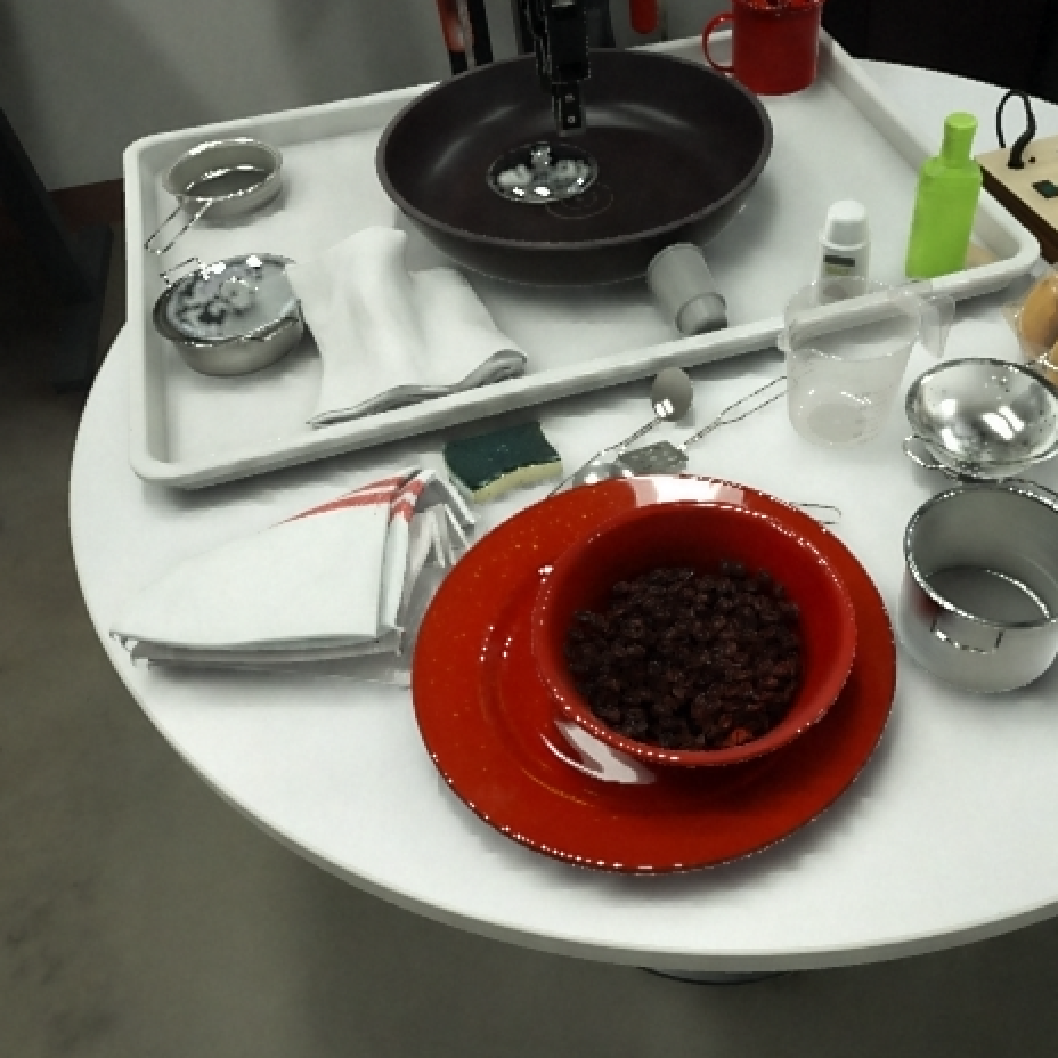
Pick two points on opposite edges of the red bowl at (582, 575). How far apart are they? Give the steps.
Physical size ≈ 16.1 cm
Opposite edges: (531, 632), (854, 632)
Apparent size = 854 - 531 = 323 px
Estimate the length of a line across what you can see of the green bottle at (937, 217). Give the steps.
Physical size ≈ 4.3 cm
Opposite edges: (912, 213), (973, 223)
Apparent size = sqrt((973 - 912)^2 + (223 - 213)^2) = 62 px
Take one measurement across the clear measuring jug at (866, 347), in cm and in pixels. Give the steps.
Physical size ≈ 10.3 cm
Opposite edges: (866, 278), (866, 444)
Apparent size = 444 - 278 = 166 px
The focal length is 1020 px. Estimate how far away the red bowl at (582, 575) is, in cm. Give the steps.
Depth = focal length * physical size / apparent size = 1020 * 16.1 / 323 = 50.8 cm
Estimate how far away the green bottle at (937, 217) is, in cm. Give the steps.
Depth = focal length * physical size / apparent size = 1020 * 4.3 / 62 = 70.7 cm
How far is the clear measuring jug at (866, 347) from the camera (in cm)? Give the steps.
Depth = focal length * physical size / apparent size = 1020 * 10.3 / 166 = 63.3 cm
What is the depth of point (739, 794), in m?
0.498
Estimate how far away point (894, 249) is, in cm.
79.3
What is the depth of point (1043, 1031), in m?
1.132
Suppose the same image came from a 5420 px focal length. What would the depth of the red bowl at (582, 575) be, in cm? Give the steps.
Depth = focal length * physical size / apparent size = 5420 * 16.1 / 323 = 270.2 cm
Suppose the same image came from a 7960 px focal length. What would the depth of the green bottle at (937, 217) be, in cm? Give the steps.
Depth = focal length * physical size / apparent size = 7960 * 4.3 / 62 = 552.1 cm
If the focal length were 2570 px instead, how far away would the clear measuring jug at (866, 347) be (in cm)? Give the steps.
Depth = focal length * physical size / apparent size = 2570 * 10.3 / 166 = 159.5 cm
